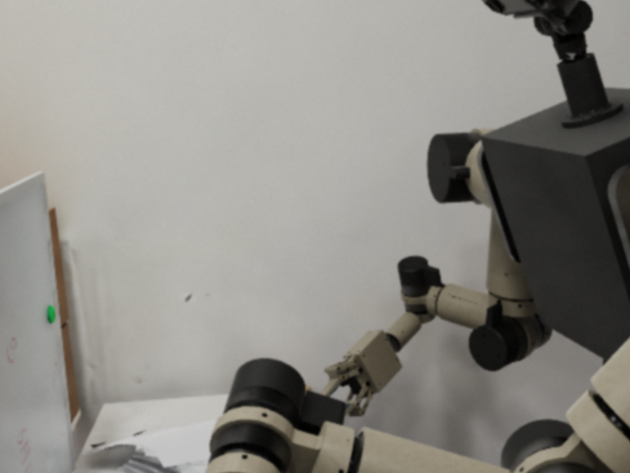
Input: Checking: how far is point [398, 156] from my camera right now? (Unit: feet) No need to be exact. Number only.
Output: 6
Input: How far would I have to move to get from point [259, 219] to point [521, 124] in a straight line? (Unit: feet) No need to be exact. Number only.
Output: 3
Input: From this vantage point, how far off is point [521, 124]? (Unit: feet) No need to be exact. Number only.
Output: 4
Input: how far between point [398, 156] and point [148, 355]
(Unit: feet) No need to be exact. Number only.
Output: 2
